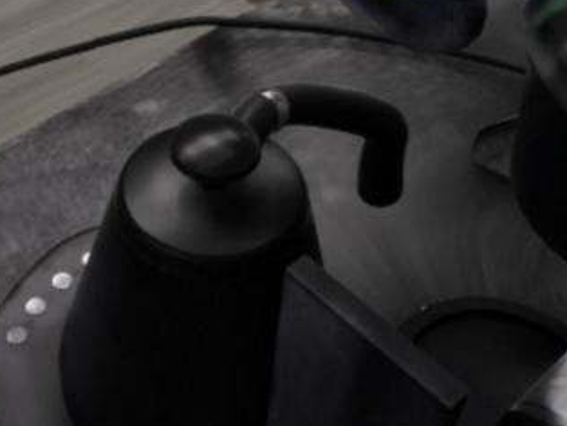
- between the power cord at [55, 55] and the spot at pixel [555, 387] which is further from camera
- The power cord at [55, 55]
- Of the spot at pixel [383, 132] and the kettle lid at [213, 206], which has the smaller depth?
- The kettle lid at [213, 206]
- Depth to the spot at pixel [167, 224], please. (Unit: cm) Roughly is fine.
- 33 cm
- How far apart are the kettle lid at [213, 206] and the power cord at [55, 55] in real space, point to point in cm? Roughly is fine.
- 40 cm
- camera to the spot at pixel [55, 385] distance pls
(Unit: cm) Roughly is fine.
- 44 cm
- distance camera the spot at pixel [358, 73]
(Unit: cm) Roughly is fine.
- 66 cm
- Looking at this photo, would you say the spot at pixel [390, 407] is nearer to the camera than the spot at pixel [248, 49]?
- Yes
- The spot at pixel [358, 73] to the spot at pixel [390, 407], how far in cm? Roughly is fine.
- 44 cm
